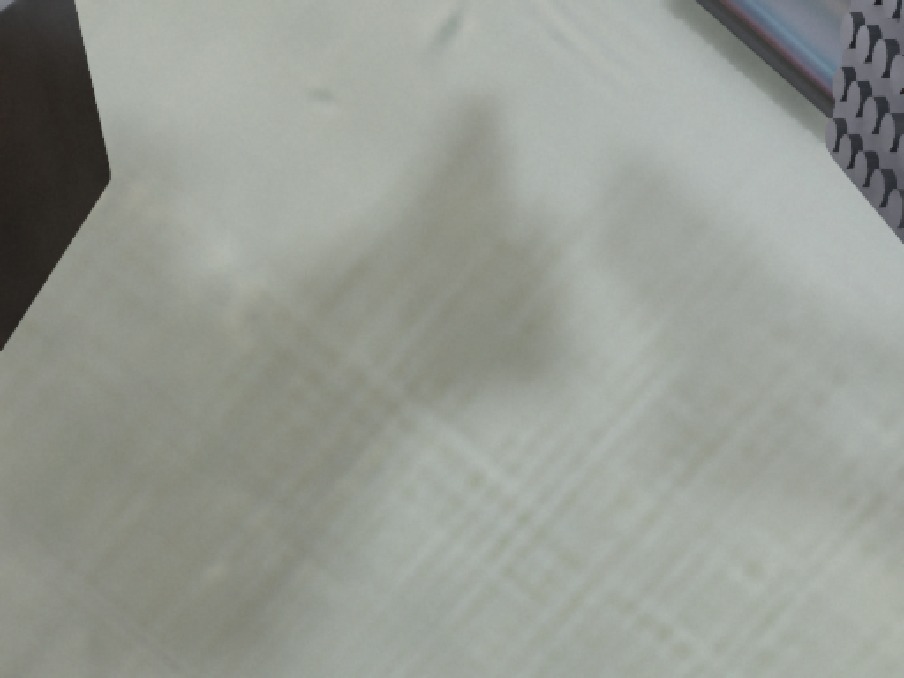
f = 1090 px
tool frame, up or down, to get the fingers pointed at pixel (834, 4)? Move the gripper down.
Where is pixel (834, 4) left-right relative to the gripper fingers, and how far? Around 7.1 centimeters right.
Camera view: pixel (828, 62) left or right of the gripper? right
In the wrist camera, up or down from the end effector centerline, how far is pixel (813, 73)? Looks like 3.2 centimeters down.
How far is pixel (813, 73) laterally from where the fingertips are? For pixel (813, 73): 6.7 centimeters right.
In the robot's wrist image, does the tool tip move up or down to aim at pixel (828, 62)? That's a move down.
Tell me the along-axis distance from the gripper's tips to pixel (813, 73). I'd say 8.8 centimeters.
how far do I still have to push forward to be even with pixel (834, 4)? That'd be 9.3 centimeters.
